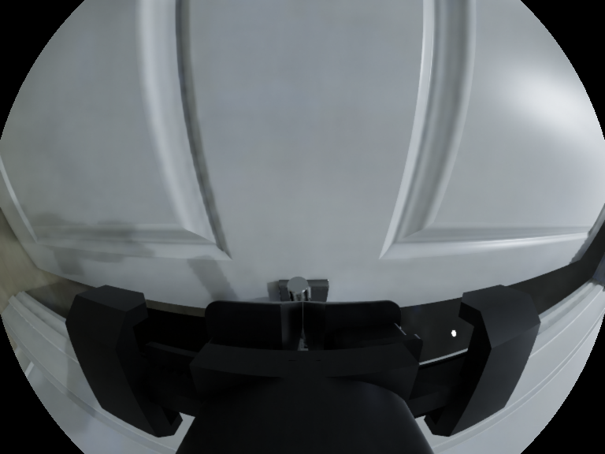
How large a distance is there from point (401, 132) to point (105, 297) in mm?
211

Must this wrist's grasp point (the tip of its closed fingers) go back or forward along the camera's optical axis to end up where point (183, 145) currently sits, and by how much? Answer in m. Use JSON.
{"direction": "forward", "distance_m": 0.027}

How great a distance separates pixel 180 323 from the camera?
610 millimetres

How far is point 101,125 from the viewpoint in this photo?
0.441 feet

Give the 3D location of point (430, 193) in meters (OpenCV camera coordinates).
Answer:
(0.132, -0.034, 0.194)

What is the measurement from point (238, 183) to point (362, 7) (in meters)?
0.179

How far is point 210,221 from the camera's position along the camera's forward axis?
0.223 m

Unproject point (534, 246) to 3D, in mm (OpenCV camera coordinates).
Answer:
(457, 38, 249)

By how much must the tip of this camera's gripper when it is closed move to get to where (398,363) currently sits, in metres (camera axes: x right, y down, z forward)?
(0.020, -0.025, -0.104)

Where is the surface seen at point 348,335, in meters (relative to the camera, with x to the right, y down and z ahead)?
(0.015, 0.035, 0.064)

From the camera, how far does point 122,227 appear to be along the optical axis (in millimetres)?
217

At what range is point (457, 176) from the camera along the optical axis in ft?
0.582

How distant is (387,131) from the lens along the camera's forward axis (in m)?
0.155

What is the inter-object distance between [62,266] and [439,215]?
0.762 metres

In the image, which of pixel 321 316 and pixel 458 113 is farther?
pixel 458 113

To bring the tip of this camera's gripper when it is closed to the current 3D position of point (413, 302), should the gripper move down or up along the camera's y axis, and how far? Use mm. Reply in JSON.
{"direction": "down", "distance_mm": 74}

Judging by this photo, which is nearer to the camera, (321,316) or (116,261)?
(321,316)

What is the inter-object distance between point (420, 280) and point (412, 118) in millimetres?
229

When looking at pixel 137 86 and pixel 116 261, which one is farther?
pixel 116 261

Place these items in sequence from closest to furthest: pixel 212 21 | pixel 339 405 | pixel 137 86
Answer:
pixel 339 405 < pixel 212 21 < pixel 137 86

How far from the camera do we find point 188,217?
212 millimetres

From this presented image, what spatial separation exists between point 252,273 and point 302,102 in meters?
0.202

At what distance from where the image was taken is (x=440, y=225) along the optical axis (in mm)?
217

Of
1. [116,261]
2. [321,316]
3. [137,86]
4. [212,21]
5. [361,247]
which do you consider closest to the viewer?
[321,316]

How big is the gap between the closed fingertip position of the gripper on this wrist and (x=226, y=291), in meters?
0.189

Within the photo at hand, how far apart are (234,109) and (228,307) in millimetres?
142

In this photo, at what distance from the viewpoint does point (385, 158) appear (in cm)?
17.0
